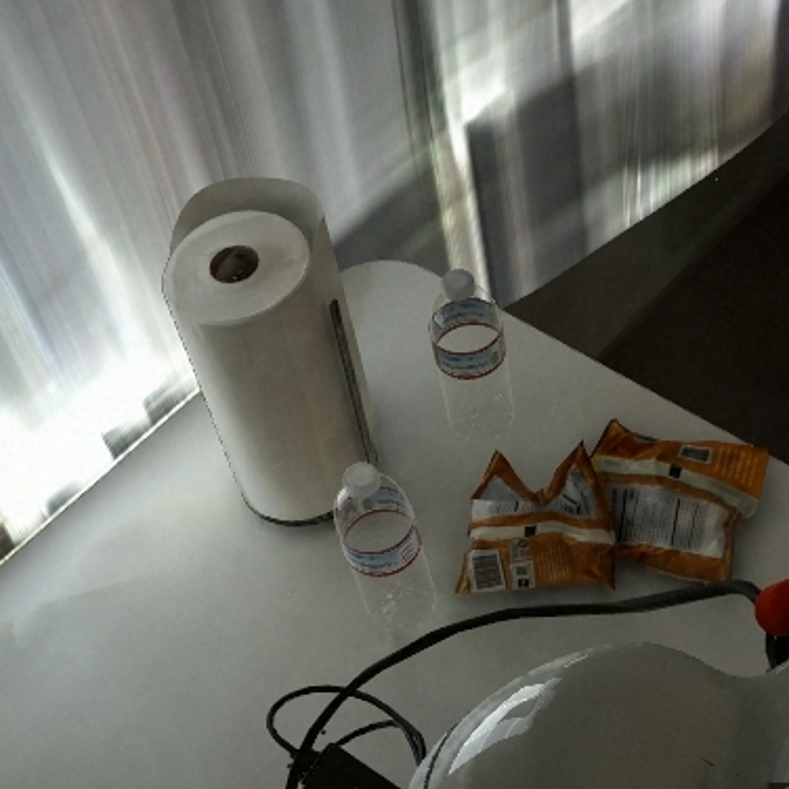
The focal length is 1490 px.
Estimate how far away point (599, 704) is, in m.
0.484
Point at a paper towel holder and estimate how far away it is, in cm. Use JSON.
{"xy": [340, 332], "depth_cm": 124.2}
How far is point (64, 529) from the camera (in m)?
1.432
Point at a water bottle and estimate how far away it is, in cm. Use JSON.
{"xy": [410, 594], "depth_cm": 124.0}
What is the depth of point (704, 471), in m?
1.287
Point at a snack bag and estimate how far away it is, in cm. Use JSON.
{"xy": [683, 496], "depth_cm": 127.6}
